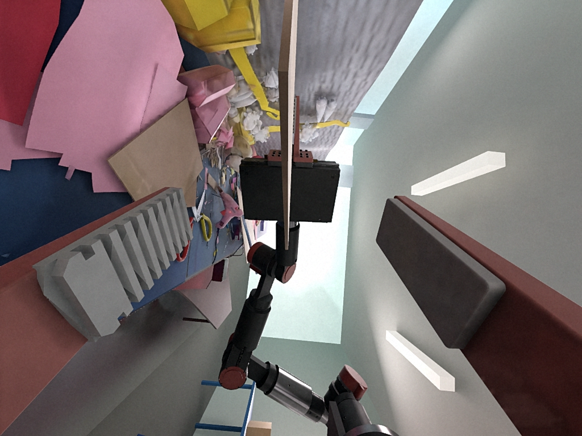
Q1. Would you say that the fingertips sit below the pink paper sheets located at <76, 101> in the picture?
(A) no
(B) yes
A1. (B)

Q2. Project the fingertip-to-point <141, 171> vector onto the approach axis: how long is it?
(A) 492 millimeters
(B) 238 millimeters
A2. (B)

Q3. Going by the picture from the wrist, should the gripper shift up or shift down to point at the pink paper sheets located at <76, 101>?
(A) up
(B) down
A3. (A)

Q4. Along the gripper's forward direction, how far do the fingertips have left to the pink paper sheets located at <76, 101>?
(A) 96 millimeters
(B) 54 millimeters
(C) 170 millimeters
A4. (C)

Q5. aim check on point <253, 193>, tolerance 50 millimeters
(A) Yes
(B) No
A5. (B)

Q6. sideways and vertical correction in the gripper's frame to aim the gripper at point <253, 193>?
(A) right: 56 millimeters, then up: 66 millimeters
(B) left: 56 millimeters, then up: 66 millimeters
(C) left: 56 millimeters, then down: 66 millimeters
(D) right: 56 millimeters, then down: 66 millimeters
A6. (C)

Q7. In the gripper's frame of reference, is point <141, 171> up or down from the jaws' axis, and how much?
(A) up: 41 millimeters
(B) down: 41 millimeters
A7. (B)

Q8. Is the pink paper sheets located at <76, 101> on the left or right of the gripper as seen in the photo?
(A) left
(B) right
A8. (A)

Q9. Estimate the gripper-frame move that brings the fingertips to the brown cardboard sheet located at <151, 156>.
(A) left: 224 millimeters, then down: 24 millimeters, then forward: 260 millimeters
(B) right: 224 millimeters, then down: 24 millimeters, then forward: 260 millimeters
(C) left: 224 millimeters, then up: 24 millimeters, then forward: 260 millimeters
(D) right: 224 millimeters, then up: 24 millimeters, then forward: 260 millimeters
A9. (A)

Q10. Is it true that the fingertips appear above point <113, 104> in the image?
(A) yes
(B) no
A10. (B)

